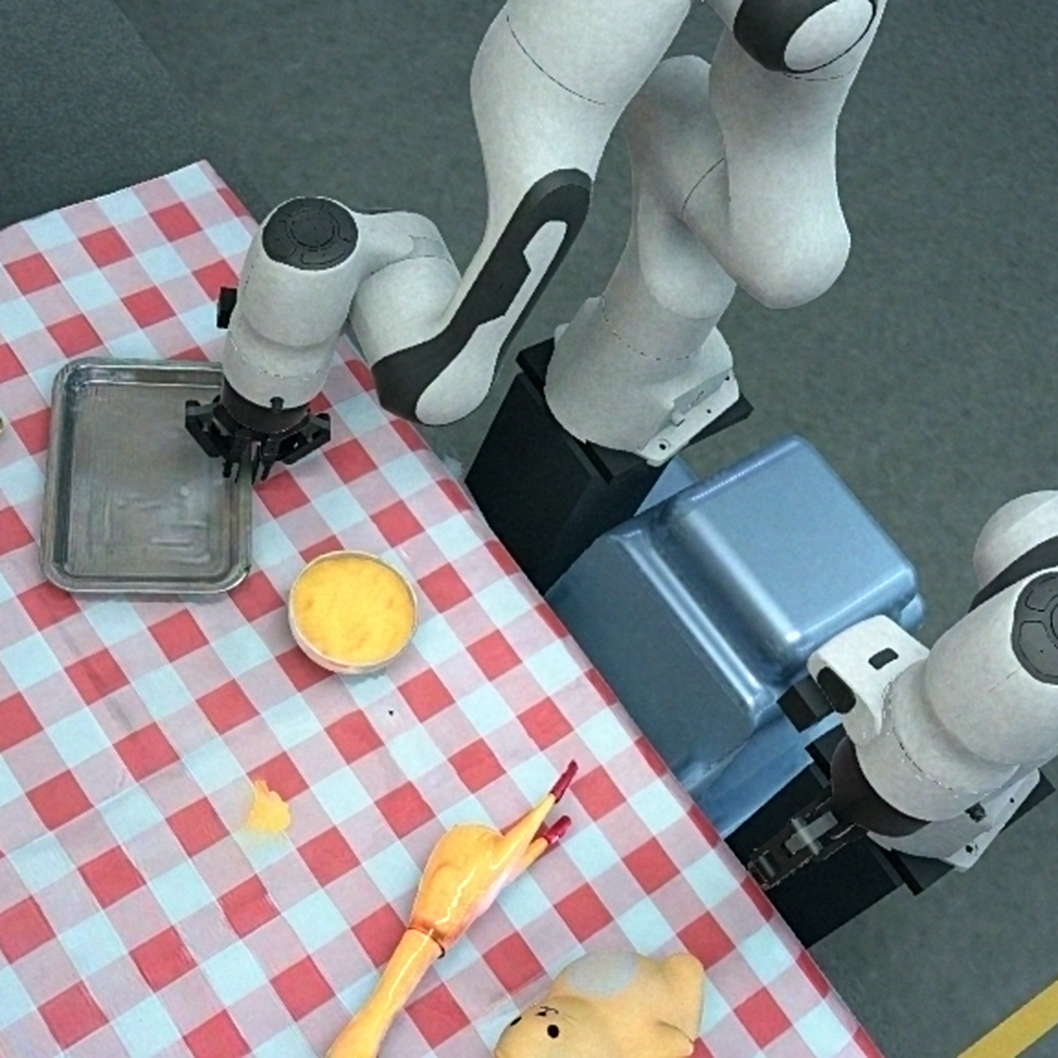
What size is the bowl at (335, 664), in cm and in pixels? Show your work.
Actual size ≈ 11.8 cm
Opposite edges: (288, 612), (418, 612)
Apparent size = 418 - 288 = 130 px
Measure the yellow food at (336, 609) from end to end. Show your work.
Actual size ≈ 10.6 cm
Opposite edges: (294, 609), (412, 609)
Apparent size = 412 - 294 = 118 px
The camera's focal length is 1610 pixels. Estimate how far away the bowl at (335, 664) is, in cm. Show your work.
Distance from the camera = focal length * actual size / apparent size = 1610 * 11.8 / 130 = 146.1 cm
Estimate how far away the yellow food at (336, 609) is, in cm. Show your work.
Distance from the camera = focal length * actual size / apparent size = 1610 * 10.6 / 118 = 144.6 cm
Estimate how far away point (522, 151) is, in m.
1.130
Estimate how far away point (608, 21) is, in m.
1.067
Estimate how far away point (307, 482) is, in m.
1.536
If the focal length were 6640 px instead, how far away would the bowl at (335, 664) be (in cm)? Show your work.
Distance from the camera = focal length * actual size / apparent size = 6640 * 11.8 / 130 = 602.7 cm
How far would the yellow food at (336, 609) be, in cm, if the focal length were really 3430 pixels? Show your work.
Distance from the camera = focal length * actual size / apparent size = 3430 * 10.6 / 118 = 308.1 cm
